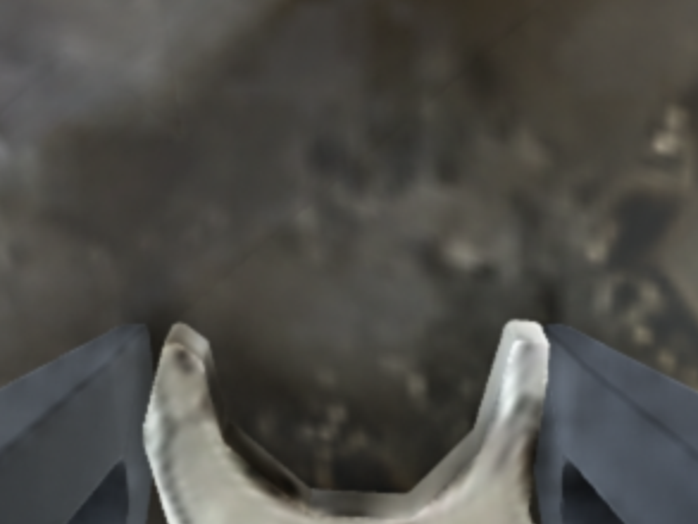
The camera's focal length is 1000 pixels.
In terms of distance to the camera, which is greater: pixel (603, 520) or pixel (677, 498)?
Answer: pixel (603, 520)
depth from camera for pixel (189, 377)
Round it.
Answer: ~10 cm
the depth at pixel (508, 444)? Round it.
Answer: ~10 cm
